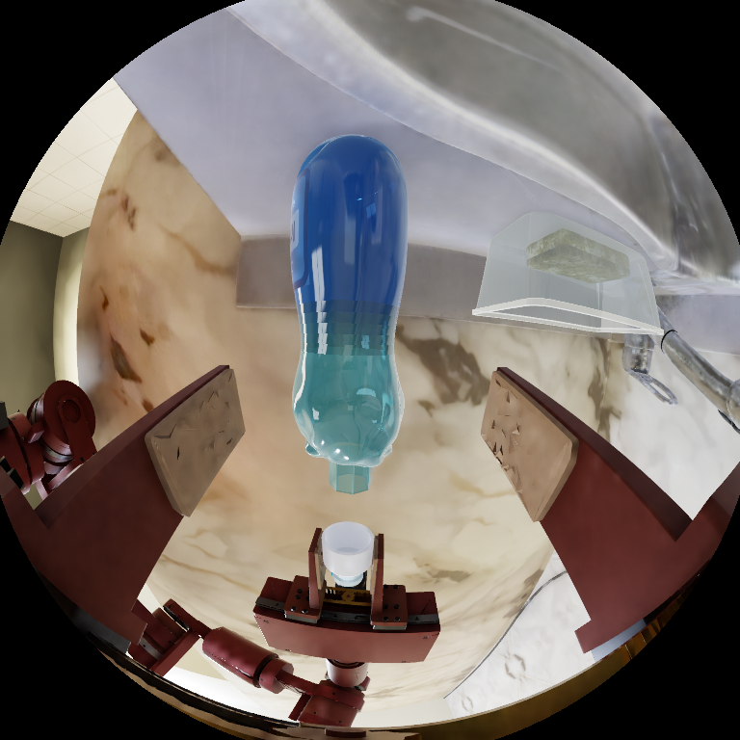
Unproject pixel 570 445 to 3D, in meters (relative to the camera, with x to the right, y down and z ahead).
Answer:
(0.036, 0.014, 0.038)

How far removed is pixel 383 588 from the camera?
16.1cm

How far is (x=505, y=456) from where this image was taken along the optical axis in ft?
0.206

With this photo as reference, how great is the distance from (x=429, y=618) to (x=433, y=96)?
11.98 inches

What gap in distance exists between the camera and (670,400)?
14.7 centimetres

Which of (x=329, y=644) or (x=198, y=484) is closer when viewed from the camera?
(x=198, y=484)

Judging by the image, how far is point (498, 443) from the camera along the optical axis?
67mm

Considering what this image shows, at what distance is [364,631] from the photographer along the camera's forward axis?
128 mm

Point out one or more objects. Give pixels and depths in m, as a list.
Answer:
- blue dish soap bottle [366, 281]: 0.100 m
- silver faucet handle [643, 360]: 0.204 m
- clear plastic sponge caddy [589, 283]: 0.137 m

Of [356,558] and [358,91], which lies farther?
[356,558]

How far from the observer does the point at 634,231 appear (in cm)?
11.2

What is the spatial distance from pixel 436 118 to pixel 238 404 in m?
0.136

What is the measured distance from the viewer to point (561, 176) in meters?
0.094

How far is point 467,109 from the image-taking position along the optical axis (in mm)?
74

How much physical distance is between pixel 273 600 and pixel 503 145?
0.320 meters

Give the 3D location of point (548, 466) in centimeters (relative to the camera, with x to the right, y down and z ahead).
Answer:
(3.6, 1.9, 4.3)

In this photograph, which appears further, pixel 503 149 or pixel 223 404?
pixel 503 149
